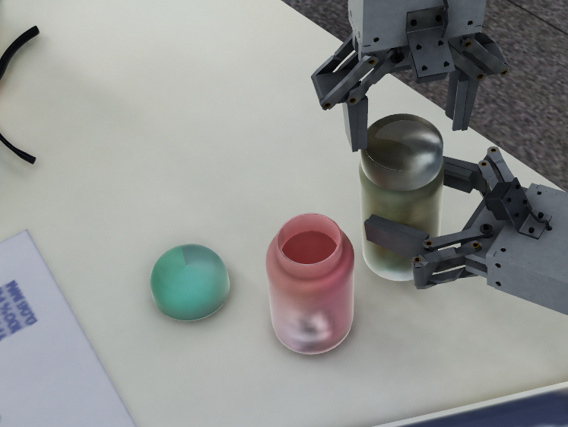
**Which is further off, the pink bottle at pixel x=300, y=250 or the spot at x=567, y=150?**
the spot at x=567, y=150

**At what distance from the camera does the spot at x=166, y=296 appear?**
0.885 m

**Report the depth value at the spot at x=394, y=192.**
0.795 m

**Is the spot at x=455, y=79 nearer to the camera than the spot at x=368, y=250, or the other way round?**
the spot at x=455, y=79

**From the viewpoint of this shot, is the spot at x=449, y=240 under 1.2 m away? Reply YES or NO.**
YES

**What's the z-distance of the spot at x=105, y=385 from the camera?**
0.864 m

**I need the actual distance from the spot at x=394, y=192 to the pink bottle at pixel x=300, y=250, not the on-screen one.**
0.117 m

